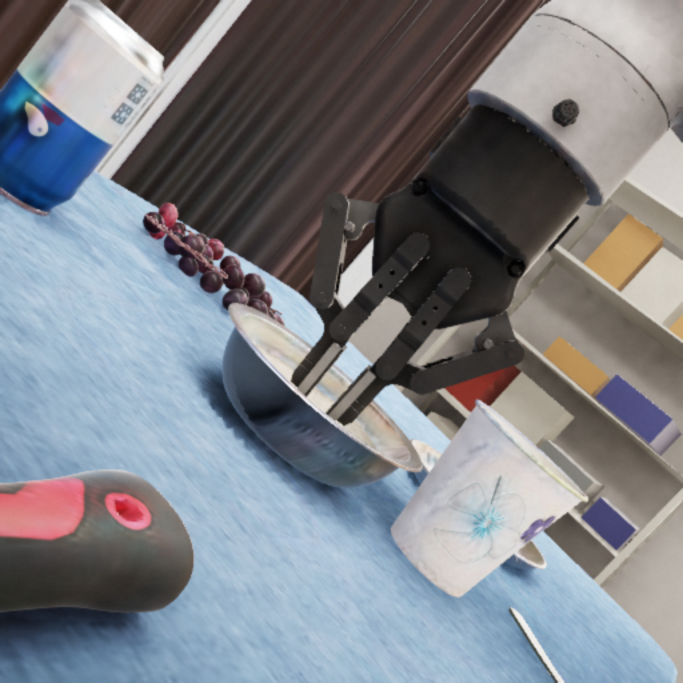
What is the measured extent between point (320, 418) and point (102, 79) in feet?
0.704

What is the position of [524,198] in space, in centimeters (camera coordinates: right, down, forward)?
(8.5, -6.6, 36.6)

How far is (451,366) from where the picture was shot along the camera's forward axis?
39.8cm

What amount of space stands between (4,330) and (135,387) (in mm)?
63

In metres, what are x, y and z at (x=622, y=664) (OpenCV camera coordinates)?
(0.205, 0.236, 0.576)

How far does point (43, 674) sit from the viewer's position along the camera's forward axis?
0.165m

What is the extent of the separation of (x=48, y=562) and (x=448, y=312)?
0.269 m

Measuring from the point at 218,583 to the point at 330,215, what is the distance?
208 mm

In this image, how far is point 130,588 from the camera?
184 millimetres

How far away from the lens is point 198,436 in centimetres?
34.2

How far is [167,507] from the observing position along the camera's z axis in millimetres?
201

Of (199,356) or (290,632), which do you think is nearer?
(290,632)

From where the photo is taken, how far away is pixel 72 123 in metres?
0.421

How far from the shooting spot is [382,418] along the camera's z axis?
1.558 ft

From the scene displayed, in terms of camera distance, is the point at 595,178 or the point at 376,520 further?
the point at 376,520

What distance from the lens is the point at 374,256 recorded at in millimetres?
402
